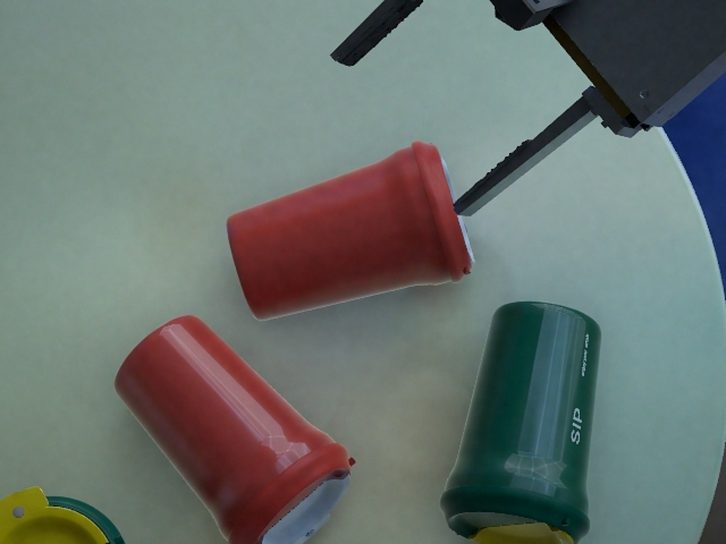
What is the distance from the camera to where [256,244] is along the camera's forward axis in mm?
1399

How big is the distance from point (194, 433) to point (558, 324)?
0.222 metres

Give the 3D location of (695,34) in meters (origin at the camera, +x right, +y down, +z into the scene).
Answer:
(0.162, -0.116, 1.152)

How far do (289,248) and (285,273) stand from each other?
0.59 inches

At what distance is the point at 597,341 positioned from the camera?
140.6cm

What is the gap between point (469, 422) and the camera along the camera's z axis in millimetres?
1389

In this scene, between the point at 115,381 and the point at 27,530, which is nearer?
the point at 27,530

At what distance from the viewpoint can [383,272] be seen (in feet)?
4.594

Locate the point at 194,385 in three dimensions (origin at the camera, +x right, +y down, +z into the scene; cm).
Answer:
(-9.7, 6.6, 136.9)

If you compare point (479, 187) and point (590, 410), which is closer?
point (479, 187)

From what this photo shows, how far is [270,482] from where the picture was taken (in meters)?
1.338

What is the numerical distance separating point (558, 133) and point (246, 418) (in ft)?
0.934

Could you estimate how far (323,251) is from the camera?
54.85 inches

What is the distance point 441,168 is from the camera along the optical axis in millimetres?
1395

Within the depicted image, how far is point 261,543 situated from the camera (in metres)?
1.371

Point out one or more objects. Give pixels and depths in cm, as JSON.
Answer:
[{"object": "red tumbler", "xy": [285, 253], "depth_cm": 139.5}, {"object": "green tumbler", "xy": [553, 355], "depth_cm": 138.2}]

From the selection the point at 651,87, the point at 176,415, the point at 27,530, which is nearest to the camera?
the point at 651,87

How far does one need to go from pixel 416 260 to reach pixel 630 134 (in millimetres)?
235
